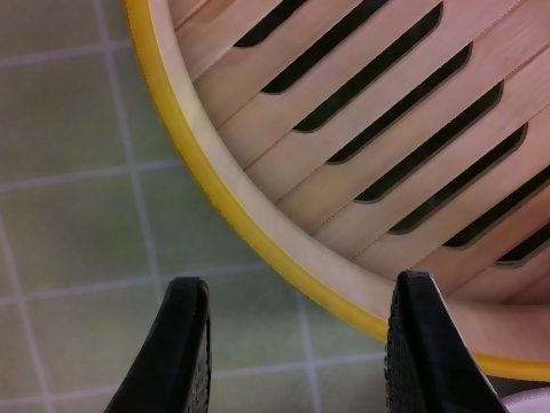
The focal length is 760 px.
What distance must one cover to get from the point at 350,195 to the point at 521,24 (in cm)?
6.6

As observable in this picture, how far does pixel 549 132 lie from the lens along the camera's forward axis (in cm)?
21.6

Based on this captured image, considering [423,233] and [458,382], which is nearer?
[458,382]

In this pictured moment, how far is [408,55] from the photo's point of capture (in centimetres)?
20.9

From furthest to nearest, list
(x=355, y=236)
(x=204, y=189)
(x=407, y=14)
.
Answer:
(x=355, y=236) > (x=407, y=14) > (x=204, y=189)

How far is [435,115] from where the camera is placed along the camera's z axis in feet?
0.704

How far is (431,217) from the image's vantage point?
0.224 meters

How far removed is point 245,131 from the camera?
0.710 feet

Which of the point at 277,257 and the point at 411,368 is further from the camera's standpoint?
the point at 277,257

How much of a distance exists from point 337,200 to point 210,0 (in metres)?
0.066

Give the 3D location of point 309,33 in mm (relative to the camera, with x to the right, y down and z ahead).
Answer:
(9, -47, 208)

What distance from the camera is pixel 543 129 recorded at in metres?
0.216

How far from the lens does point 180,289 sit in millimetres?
119

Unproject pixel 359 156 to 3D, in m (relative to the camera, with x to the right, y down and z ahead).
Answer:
(0.024, -0.014, 0.218)

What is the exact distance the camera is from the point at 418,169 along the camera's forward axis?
0.220 metres

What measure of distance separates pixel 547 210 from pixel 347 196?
58mm
